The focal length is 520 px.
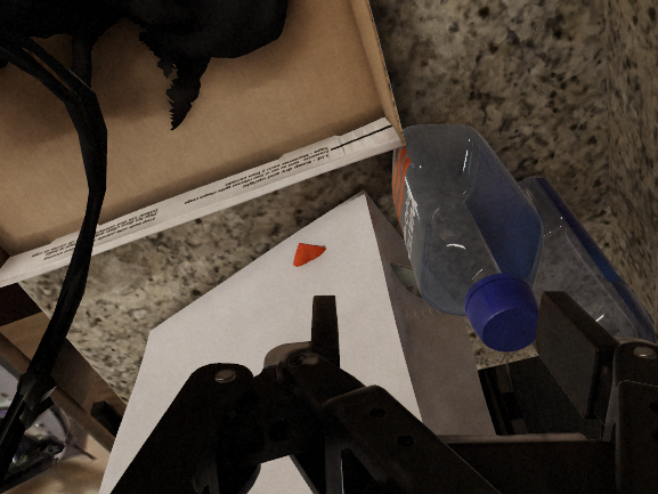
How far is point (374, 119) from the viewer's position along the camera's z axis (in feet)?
1.154

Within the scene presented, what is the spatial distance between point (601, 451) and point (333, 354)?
6.1cm

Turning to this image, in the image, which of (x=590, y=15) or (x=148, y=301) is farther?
(x=148, y=301)

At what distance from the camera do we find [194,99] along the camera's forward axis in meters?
0.339

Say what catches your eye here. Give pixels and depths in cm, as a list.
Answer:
- water bottle (451, 207): 25.2 cm

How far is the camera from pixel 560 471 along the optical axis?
86 mm

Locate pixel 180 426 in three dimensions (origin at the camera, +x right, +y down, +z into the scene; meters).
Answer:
(-0.028, 0.034, 0.097)

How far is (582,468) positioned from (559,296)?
0.077 metres

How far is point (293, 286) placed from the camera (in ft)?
1.180

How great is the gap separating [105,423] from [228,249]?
1656mm

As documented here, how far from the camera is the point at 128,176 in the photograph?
371mm

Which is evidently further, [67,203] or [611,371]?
[67,203]

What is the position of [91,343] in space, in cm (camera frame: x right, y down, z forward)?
(-21.6, 8.8, 47.1)

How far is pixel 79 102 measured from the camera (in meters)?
0.112

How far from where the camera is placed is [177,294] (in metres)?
0.440

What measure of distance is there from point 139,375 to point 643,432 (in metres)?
0.394

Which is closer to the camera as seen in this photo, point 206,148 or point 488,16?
point 488,16

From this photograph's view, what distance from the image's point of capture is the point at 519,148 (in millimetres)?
369
